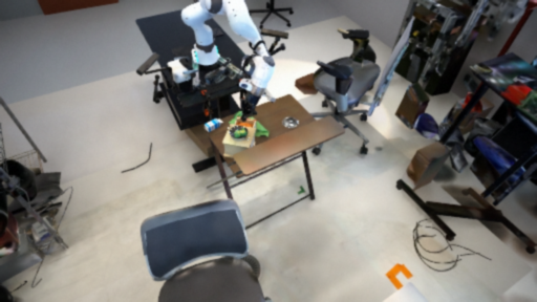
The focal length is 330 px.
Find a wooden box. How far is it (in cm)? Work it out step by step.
Location: (232, 148)
Edges: (224, 136), (254, 138)
Apparent span = sqrt((254 - 224)^2 + (138 - 136)^2) = 30 px
Physical span ≈ 16.3 cm
Distance from the camera = focal length * physical span / apparent span = 330 * 16.3 / 30 = 179.3 cm
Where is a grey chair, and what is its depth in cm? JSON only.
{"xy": [233, 277], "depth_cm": 164.0}
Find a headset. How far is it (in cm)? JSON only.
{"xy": [184, 73], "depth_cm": 200.4}
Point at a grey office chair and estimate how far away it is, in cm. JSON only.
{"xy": [359, 76], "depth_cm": 264.8}
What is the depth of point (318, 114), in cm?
291.8
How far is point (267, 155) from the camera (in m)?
1.669
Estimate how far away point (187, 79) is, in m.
2.018
